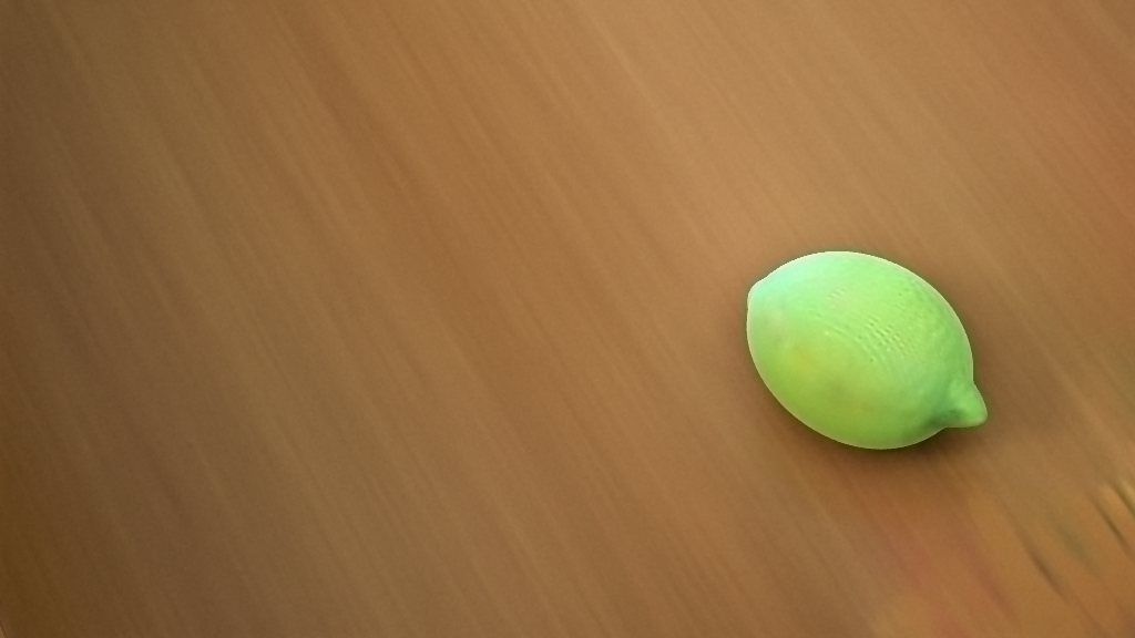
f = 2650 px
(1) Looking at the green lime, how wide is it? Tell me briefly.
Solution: That'd be about 51mm.
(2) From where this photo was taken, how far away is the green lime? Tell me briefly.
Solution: 637mm or so.
